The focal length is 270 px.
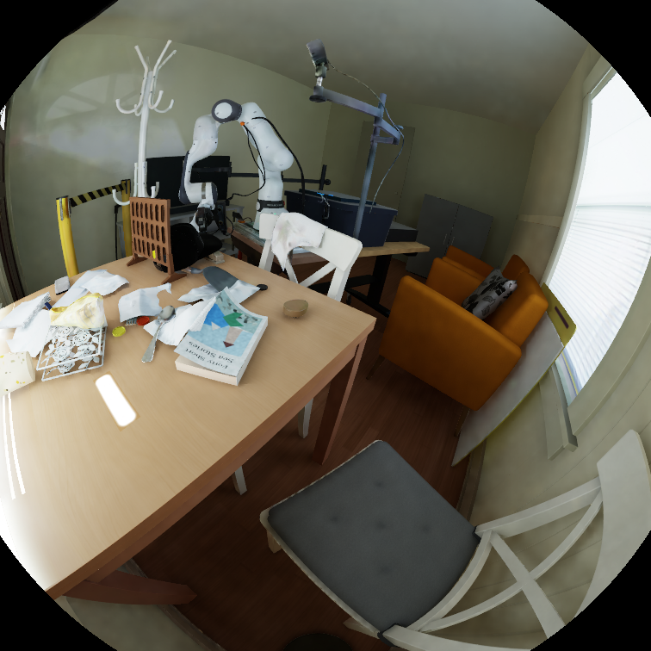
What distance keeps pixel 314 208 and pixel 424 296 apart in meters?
0.702

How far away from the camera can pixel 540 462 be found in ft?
1.786

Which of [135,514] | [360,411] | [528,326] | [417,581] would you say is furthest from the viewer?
[360,411]

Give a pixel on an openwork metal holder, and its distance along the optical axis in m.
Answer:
(63, 349), 0.340 m

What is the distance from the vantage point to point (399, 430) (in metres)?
1.280

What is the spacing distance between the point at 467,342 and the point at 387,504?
80.4cm

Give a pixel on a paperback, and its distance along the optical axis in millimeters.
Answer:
[220,337], 486 millimeters

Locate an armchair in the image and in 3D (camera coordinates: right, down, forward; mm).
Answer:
(419, 340), at (452, 73, 1223)

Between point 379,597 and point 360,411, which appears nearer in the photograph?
point 379,597

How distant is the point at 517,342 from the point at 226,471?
1.186 metres

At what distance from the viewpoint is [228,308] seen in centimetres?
54.5

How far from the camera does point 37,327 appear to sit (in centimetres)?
39.0

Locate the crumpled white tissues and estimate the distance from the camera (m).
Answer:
[171, 331], 0.481 m

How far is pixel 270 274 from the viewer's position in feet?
2.757

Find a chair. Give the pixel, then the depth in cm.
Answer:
[400, 550], 41.3 cm

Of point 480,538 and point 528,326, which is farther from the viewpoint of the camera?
point 528,326

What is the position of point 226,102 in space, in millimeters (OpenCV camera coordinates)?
(-377, -858, 720)

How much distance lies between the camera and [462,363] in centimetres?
110.6

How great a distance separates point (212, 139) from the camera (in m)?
0.856

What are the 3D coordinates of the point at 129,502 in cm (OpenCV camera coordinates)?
(-24.6, 22.4, 21.8)

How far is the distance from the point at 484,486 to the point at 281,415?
985mm

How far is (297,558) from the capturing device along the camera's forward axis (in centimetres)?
41.3

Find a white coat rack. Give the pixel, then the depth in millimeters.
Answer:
(148,102), 683 millimeters
